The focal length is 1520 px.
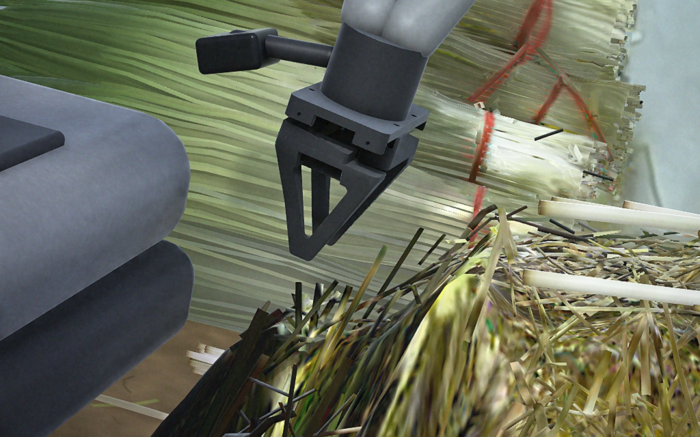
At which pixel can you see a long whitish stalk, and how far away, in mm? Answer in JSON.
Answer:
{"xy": [130, 407], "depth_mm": 1012}

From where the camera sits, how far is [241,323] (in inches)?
44.87

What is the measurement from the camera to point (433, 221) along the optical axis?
1.076 m

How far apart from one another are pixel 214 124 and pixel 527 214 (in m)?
0.237

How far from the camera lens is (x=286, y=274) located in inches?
44.22

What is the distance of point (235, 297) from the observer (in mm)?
1128

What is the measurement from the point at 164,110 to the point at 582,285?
56.5cm

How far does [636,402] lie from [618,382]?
11 mm

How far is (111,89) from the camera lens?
1149mm

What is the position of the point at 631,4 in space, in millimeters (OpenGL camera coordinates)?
(224, 170, -1210)

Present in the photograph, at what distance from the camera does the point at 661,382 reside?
25.29 inches

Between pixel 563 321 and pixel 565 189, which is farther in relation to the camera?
pixel 565 189

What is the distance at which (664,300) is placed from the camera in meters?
0.627

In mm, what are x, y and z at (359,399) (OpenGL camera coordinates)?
(5, -87, -736)

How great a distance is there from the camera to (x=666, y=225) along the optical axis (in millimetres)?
668

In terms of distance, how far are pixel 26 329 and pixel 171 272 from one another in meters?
0.162

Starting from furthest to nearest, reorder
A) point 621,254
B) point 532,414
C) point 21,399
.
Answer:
point 21,399
point 621,254
point 532,414

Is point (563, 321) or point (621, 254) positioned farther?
point (621, 254)
